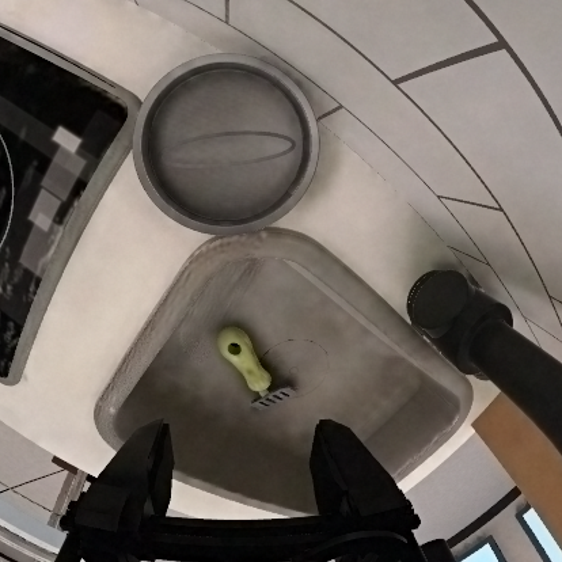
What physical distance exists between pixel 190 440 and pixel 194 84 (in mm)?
225

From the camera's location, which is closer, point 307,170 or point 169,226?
point 307,170

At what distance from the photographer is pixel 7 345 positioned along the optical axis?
0.456 ft

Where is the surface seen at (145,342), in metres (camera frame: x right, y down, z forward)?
(-0.066, 0.031, 0.150)

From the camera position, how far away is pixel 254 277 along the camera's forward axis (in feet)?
0.737

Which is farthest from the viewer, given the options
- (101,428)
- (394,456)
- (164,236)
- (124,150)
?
(394,456)

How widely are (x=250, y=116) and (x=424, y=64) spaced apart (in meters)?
0.070

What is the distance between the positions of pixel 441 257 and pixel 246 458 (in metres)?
0.206

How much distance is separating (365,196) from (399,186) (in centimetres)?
1.7

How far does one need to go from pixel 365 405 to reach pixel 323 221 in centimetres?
20.7

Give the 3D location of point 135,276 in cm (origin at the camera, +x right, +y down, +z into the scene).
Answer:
(-6.9, -0.2, 14.4)

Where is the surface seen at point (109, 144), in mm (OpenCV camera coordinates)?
(-72, -59, 117)

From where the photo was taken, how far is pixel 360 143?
12.5cm

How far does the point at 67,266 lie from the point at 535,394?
0.676 feet

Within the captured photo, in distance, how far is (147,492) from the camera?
6.9 cm

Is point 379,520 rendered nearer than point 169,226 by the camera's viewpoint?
Yes

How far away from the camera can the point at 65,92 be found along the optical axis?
10.4cm

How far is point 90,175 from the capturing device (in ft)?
0.394

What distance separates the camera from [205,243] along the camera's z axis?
0.142 m

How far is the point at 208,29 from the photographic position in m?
0.097

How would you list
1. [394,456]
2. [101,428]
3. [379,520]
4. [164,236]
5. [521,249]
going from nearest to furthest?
[379,520] < [521,249] < [164,236] < [101,428] < [394,456]

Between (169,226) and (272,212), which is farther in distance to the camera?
(169,226)

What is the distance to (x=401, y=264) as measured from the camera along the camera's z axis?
165 mm
